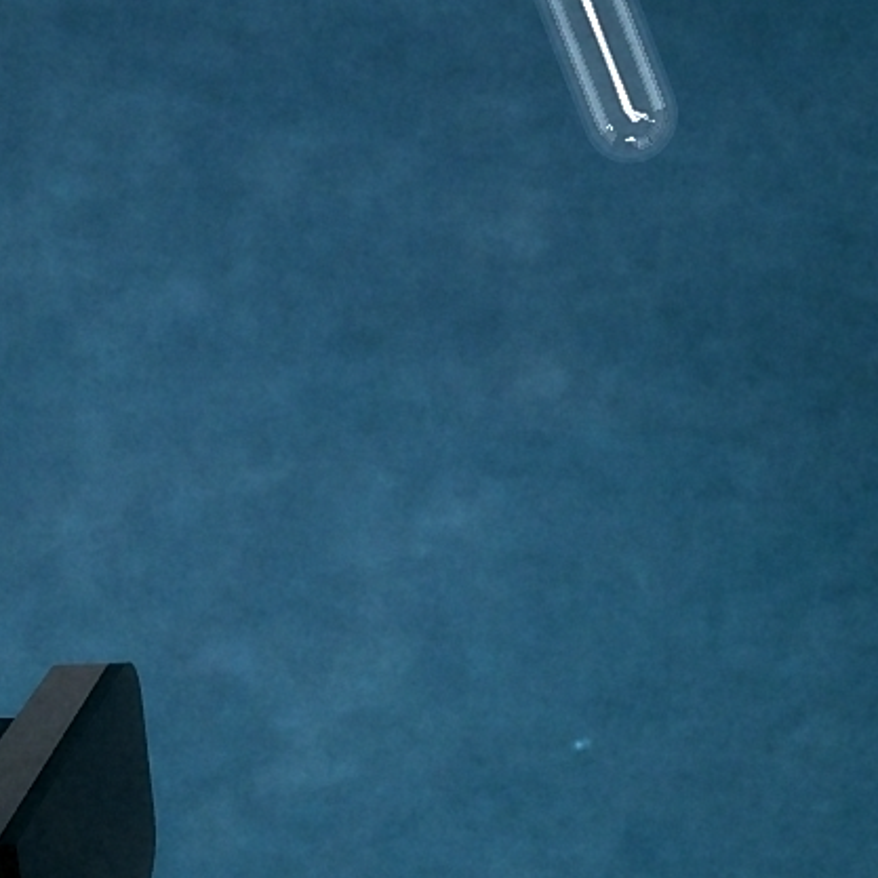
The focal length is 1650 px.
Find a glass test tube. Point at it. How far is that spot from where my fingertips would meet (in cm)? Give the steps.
Where the fingertips would meet: at (524, 741), depth ≈ 15.3 cm
Glass test tube: at (620, 106), depth ≈ 33.3 cm
Forward = object depth - fingertip depth = 33.3 - 15.3 = 18.0 cm
Right of the fingertips ≈ 2.8 cm
Down from the fingertips ≈ -10.2 cm
Distance = √(forward² + right² + down²) = √(18.0² + 2.8² + (-10.2)²) = 20.9 cm
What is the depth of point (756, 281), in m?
0.36
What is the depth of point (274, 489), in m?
0.38
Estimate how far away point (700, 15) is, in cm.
34.6
